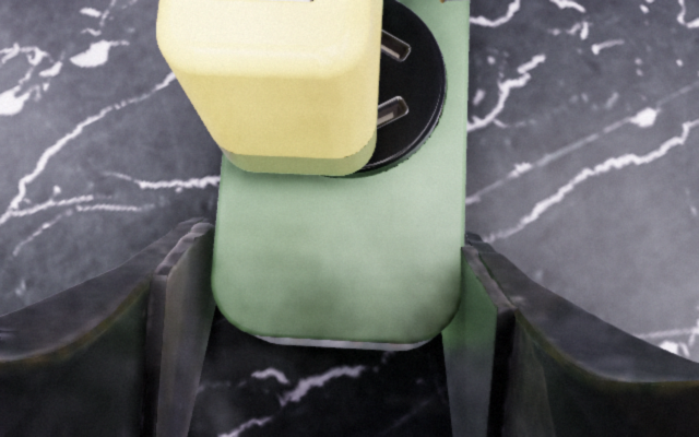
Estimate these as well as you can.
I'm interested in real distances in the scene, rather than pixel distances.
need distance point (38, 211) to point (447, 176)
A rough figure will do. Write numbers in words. Nine centimetres.
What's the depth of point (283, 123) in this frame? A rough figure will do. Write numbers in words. Ten centimetres.
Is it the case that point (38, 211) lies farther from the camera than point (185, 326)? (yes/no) Yes.
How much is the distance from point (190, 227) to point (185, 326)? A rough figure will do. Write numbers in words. Two centimetres.
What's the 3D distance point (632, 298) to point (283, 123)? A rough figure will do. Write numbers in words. Nine centimetres.
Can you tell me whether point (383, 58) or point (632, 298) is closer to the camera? Point (383, 58).
